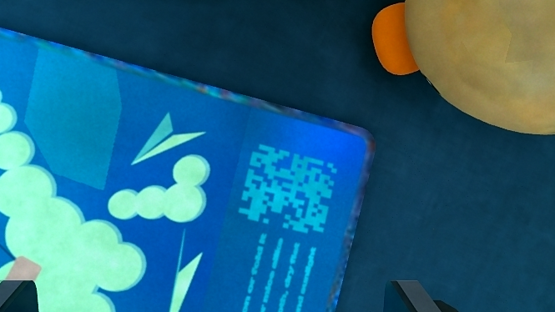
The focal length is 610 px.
| the spot at column 263, row 143 left or right of hand | right |
| the spot at column 76, row 108 along-axis distance ahead of gripper (centimeters) | 8.2 |
| the spot at column 76, row 108 lateral position vs fingertips (centimeters) | left: 5.3 |
| fingers to the spot at column 234, row 254 forward along the tool axis (centimeters) | 8.2 |
